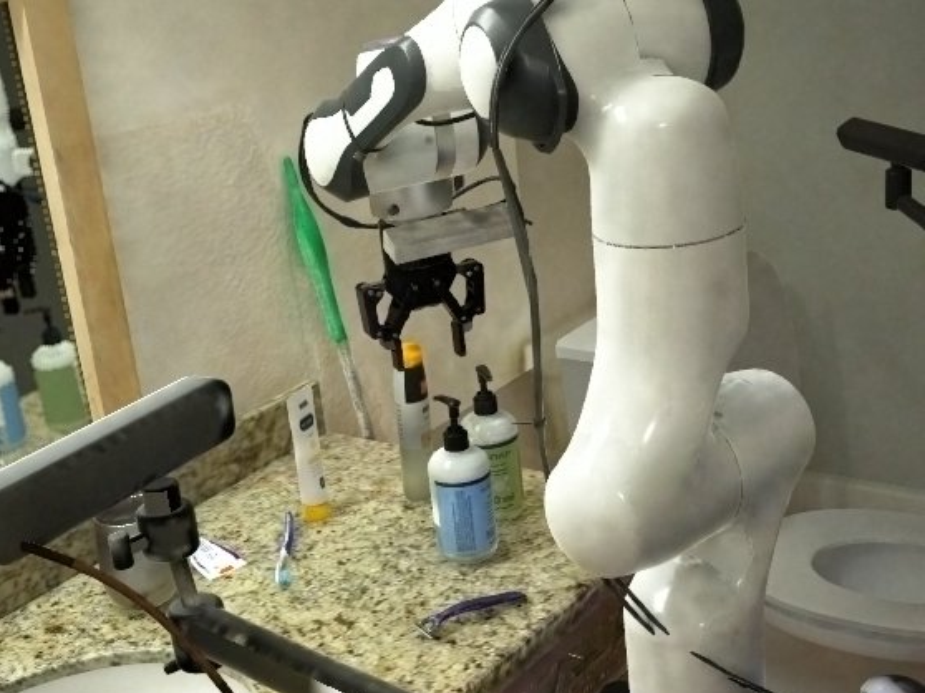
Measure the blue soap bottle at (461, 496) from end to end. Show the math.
Actual size ≈ 12.6 cm
Endpoints: (457, 452), (469, 563)
Apparent size = sqrt((469 - 457)^2 + (563 - 452)^2) = 112 px
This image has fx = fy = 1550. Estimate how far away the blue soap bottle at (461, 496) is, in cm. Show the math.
Distance from the camera = focal length * actual size / apparent size = 1550 * 12.6 / 112 = 174.4 cm
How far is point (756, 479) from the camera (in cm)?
117.1
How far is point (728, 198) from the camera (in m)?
1.08
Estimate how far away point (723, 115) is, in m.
1.08
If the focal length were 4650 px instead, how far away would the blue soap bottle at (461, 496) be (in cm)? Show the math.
Distance from the camera = focal length * actual size / apparent size = 4650 * 12.6 / 112 = 523.1 cm
